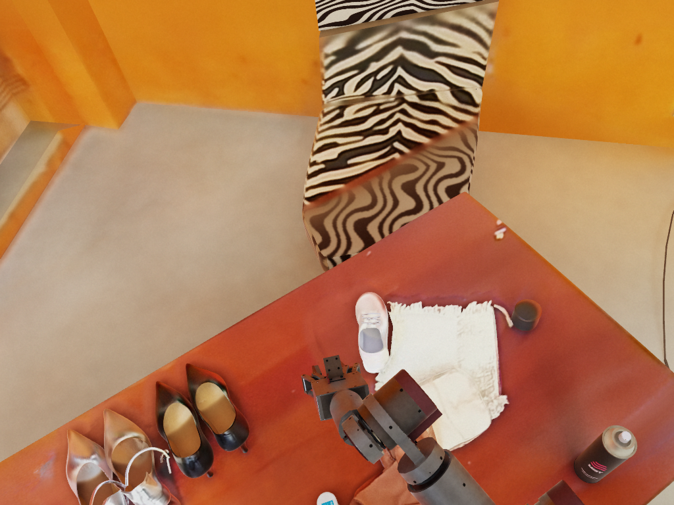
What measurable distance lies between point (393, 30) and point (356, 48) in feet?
0.44

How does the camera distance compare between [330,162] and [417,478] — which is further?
[330,162]

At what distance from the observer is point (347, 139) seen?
193.1 centimetres

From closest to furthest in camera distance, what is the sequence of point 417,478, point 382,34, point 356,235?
point 417,478 → point 356,235 → point 382,34

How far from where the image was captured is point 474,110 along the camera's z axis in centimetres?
195.2

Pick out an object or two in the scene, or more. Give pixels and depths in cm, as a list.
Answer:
- white sneaker [365,310]: 119.2 cm
- cream fringed towel [424,346]: 115.0 cm
- black spray can [617,436]: 87.0 cm
- silver block heel shoe [143,482]: 93.8 cm
- black pointed pump [221,420]: 109.4 cm

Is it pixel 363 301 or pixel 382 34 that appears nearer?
pixel 363 301

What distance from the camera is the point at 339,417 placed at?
2.492 ft

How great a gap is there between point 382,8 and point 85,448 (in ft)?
4.96

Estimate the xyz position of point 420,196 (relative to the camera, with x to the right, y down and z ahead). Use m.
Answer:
(0.260, -0.176, 1.774)

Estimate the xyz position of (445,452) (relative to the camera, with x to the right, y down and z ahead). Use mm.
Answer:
(141, 260, 739)

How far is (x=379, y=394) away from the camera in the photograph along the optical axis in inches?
27.92

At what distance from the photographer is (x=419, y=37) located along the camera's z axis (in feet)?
6.20

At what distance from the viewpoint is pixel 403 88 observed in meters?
2.04

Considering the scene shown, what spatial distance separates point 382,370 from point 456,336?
0.554 feet

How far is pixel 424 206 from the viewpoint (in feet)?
5.75

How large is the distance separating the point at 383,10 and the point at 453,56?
29.7cm

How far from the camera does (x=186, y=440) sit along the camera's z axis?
3.557 feet
